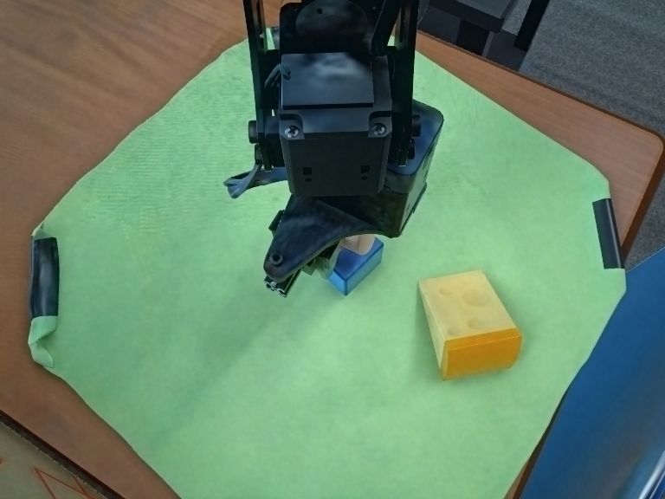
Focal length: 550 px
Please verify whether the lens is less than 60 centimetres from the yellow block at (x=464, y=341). Yes
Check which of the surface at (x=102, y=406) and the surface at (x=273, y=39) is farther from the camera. The surface at (x=273, y=39)
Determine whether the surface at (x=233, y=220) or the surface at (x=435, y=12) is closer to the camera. The surface at (x=233, y=220)
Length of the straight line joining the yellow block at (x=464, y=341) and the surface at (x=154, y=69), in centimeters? 26.4 centimetres
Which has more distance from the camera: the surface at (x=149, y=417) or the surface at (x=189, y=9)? The surface at (x=189, y=9)
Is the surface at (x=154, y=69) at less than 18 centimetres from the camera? No
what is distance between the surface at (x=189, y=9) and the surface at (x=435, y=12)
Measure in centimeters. 81.0 centimetres
